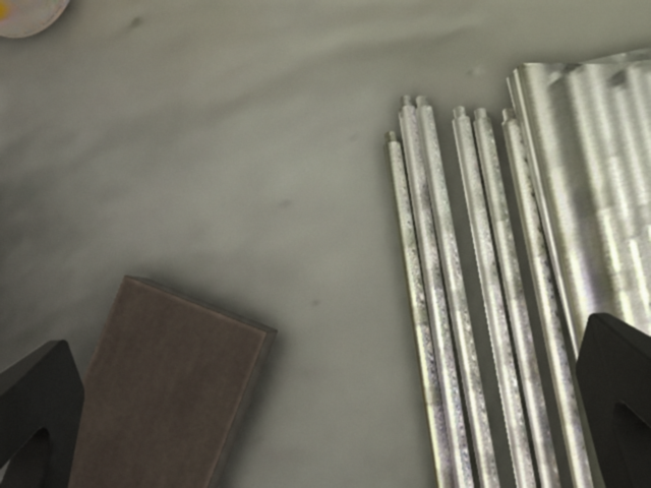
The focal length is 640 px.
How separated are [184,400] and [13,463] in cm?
17.5

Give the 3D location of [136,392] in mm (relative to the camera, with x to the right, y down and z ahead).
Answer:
(-81, 64, 277)

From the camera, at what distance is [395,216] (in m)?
0.291

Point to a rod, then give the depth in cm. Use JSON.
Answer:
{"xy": [493, 173], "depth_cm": 28.6}

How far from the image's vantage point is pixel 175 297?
0.279 meters

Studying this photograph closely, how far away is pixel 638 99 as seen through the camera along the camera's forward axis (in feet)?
0.902

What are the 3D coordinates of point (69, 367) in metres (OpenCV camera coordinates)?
(-0.044, 0.021, 0.112)

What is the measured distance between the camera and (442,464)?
27.6 centimetres

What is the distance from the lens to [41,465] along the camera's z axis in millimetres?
102

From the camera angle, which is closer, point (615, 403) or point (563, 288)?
point (615, 403)

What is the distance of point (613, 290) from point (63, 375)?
0.229 m

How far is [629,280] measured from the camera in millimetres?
268

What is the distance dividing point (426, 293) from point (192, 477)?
5.01 inches

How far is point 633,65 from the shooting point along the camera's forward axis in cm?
27.7

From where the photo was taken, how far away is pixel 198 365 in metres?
0.275

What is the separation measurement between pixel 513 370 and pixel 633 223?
80 millimetres

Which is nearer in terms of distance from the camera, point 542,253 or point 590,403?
point 590,403
